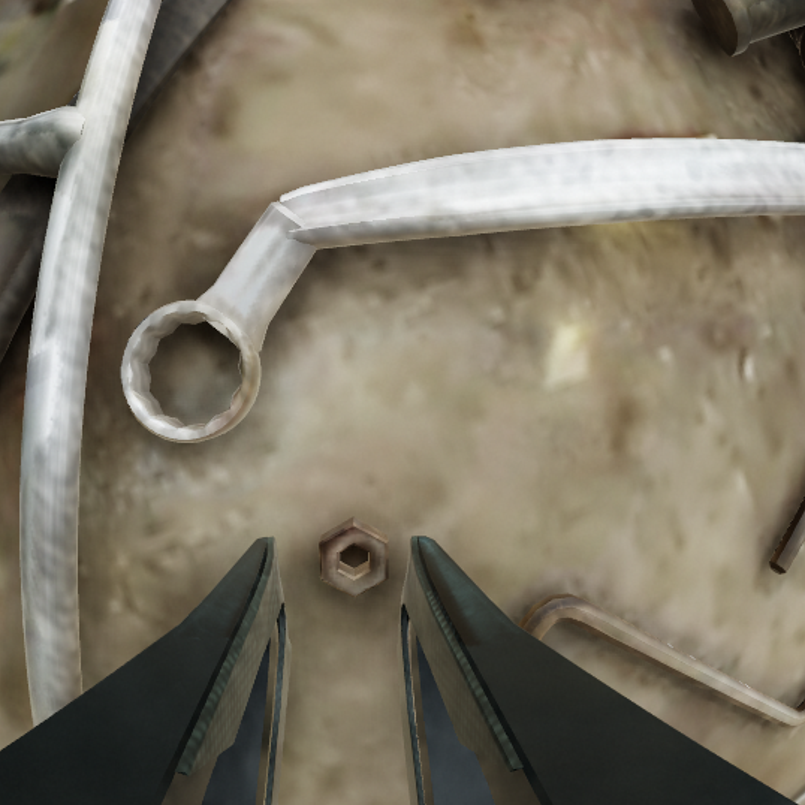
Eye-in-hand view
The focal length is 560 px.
I'd like to know the width of the hex nut. Spell it out.
Answer: thirteen millimetres
